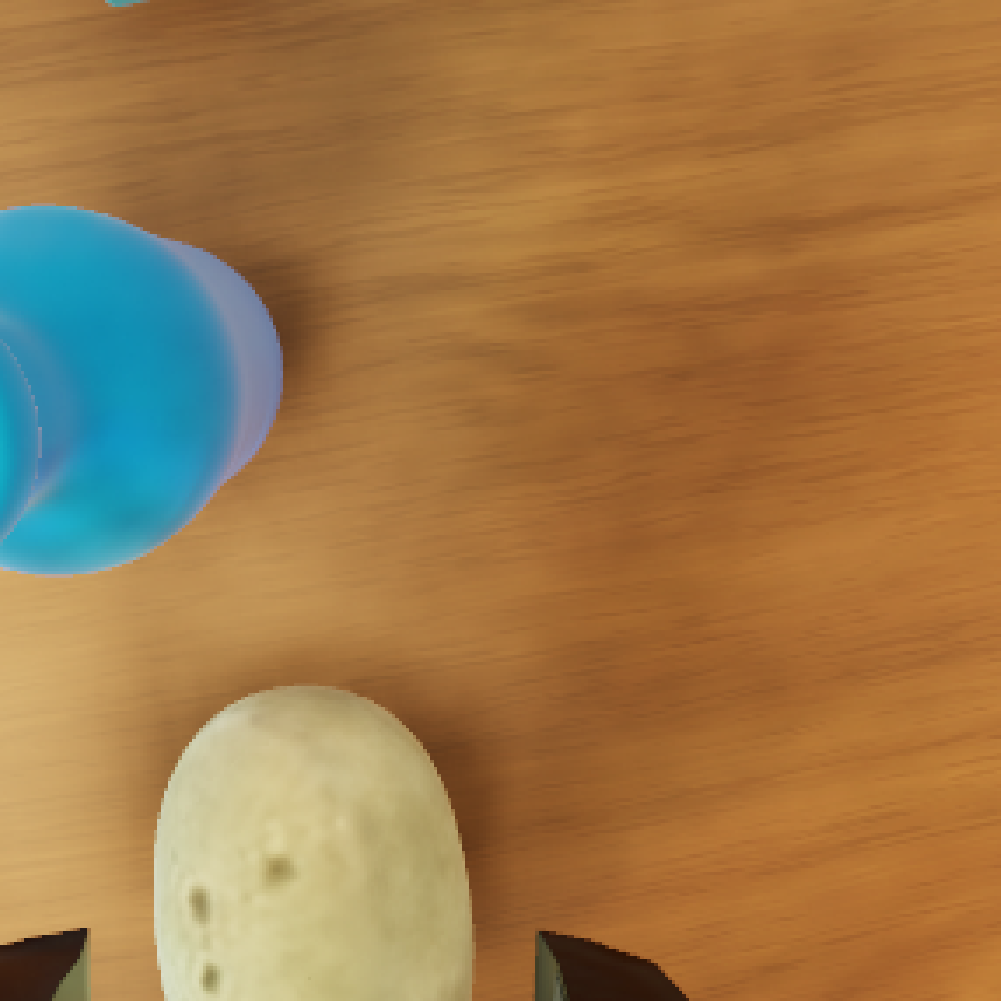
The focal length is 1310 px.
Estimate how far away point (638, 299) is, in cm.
17.2
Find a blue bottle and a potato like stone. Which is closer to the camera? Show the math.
Blue bottle: at (47, 421), depth ≈ 8.4 cm
Potato like stone: at (260, 820), depth ≈ 15.5 cm
Comparison: 8.4 < 15.5
Closer to the camera: blue bottle
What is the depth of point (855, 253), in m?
0.17
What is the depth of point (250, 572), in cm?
18.1
